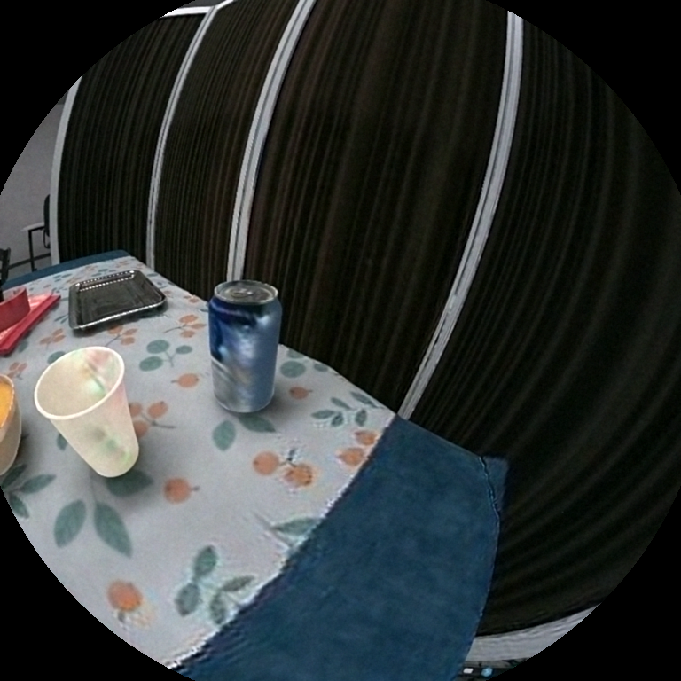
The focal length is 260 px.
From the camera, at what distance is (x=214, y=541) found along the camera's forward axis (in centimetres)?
11.9

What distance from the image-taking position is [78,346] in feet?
0.729

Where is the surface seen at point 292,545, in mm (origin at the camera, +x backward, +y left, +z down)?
(-133, 33, 140)

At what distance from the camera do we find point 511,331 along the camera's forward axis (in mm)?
248

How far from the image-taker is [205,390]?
24.2cm

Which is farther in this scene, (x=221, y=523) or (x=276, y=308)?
(x=276, y=308)

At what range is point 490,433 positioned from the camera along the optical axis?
237 mm

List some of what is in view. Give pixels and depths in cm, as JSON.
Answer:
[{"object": "cup", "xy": [91, 413], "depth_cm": 9.5}, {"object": "blue drink can", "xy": [253, 340], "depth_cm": 19.4}, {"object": "red calendar", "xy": [54, 301], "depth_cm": 26.7}, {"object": "silver metal tray", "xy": [127, 299], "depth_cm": 36.2}]

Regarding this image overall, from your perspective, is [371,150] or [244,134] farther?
[244,134]

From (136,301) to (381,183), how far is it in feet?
1.624

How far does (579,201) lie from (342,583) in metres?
0.370

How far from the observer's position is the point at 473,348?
334mm

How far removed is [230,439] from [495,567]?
27.3 cm

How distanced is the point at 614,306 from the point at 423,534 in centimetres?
22.8

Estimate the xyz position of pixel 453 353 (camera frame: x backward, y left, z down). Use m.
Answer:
(-0.398, -0.189, 0.022)

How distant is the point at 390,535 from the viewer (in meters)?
0.152

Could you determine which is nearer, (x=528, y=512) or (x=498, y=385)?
(x=528, y=512)

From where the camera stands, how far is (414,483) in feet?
0.655
